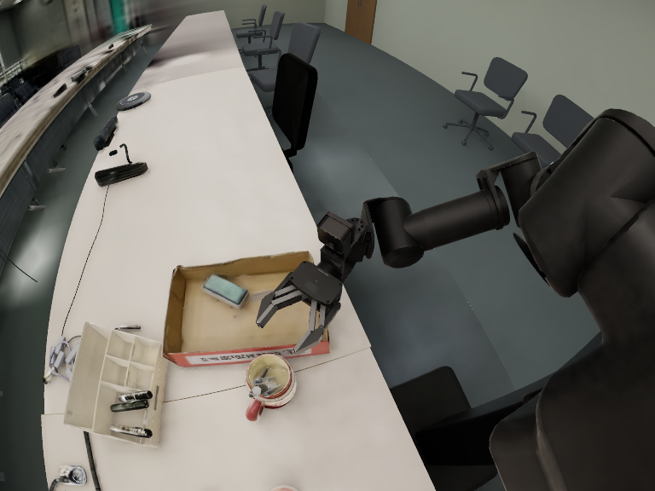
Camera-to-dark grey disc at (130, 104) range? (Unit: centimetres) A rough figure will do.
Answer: 131
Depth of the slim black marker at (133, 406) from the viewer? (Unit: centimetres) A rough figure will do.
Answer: 41
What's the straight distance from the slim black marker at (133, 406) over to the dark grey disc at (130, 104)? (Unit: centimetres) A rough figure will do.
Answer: 164
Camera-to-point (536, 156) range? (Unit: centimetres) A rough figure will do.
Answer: 39
